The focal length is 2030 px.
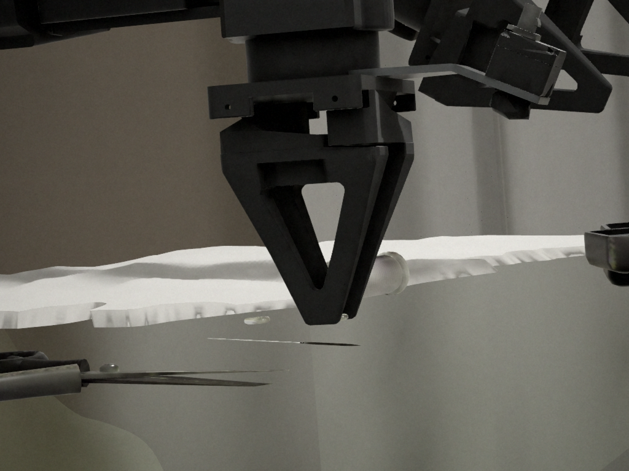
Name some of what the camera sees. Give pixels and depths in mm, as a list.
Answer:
- white cloth [230, 276]: 1060 mm
- black handled scissors [25, 378]: 645 mm

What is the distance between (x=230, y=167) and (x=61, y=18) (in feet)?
1.08

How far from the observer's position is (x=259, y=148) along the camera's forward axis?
2.728ft

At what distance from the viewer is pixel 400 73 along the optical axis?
0.83 metres

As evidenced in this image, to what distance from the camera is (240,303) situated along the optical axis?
949mm

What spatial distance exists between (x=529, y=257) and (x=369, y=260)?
309mm

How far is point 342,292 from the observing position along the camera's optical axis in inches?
33.16

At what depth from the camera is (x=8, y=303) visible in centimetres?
101.3

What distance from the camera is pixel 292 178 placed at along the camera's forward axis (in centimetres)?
83.7

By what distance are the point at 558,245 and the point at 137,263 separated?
24.9cm

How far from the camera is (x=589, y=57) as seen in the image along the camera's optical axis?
42.06 inches

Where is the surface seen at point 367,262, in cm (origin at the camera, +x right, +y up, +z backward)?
(2.3, -1.1, -86.9)

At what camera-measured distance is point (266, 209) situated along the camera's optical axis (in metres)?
0.84

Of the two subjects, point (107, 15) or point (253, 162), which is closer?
point (253, 162)

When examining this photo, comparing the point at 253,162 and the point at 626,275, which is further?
the point at 626,275

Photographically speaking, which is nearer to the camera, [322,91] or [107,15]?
[322,91]

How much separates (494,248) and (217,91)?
394 millimetres

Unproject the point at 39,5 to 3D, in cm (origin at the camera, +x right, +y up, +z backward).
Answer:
(-15.4, 12.9, -113.7)
